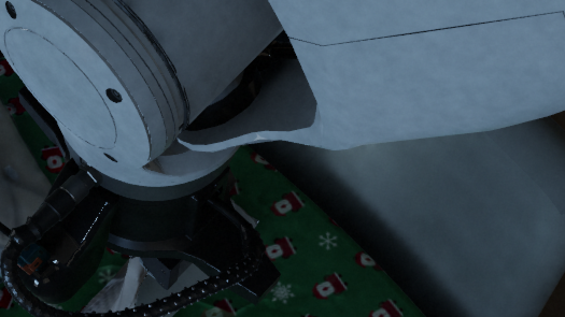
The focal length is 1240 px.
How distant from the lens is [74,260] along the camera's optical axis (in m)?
0.509

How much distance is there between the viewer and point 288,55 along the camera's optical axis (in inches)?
17.58

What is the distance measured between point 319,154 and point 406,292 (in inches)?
4.19

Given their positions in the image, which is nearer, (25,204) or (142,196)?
(142,196)

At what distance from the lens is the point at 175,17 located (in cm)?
38.9

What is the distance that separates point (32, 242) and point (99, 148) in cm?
7.0

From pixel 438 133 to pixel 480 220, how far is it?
14.34 inches

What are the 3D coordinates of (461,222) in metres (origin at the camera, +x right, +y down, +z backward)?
(0.106, 0.039, -0.750)

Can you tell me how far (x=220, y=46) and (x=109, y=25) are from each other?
0.134 feet

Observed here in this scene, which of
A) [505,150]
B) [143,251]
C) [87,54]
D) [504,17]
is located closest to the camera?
[504,17]

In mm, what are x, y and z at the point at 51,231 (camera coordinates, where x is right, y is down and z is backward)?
(-96, 30, -510)

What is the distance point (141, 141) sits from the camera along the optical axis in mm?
397

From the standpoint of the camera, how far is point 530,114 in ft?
1.207

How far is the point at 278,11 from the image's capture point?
36.9cm

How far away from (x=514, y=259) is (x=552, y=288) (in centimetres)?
3.4

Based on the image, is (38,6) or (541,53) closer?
(541,53)

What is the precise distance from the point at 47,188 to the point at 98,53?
16.35 inches

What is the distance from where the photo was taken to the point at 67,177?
1.648 feet

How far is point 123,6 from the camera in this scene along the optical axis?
1.252ft

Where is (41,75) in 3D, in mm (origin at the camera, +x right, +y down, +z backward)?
(-80, -27, -408)

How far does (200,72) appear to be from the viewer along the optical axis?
1.311 feet

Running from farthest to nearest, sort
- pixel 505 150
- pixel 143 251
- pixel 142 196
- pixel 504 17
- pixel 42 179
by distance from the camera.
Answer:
pixel 42 179
pixel 505 150
pixel 143 251
pixel 142 196
pixel 504 17

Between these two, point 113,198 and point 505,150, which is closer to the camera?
point 113,198
